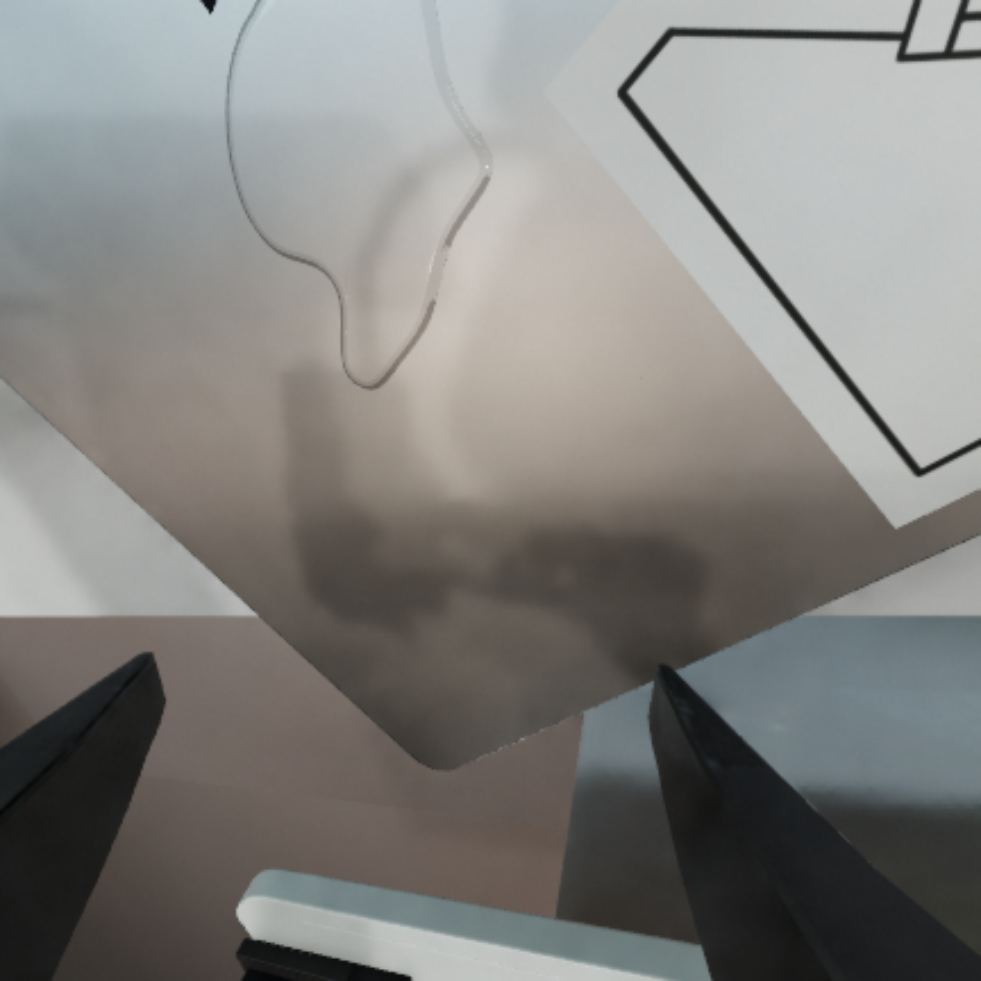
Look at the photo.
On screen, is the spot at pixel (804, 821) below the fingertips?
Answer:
yes
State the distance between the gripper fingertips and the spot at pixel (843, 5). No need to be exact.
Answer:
12 cm
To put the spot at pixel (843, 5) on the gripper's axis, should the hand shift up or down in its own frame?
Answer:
up
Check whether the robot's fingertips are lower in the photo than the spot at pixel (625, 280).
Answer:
yes
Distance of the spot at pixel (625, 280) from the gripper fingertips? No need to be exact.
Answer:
8 cm
